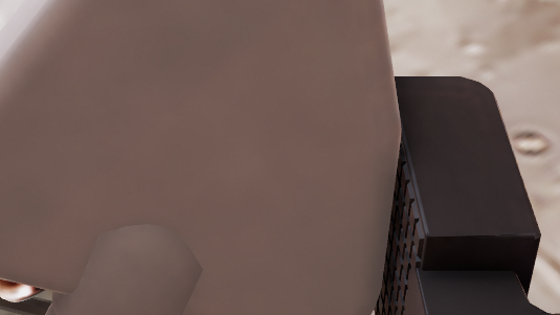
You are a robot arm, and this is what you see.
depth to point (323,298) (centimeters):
9.0
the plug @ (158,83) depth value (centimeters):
8.1
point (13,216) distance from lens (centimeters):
8.6
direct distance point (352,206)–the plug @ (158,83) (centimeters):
1.6
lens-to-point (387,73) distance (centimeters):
8.2
